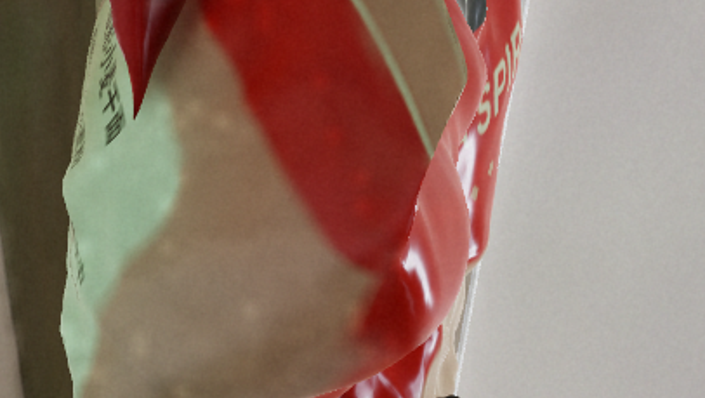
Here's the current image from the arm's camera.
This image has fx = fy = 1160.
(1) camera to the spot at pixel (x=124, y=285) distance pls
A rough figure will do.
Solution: about 5 in
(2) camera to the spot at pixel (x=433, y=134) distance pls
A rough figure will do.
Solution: about 3 in
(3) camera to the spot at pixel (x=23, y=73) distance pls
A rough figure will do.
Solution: about 5 in
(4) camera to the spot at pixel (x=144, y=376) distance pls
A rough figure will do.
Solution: about 5 in
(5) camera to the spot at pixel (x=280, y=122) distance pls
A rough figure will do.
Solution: about 4 in
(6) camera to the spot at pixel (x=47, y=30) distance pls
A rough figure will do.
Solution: about 6 in
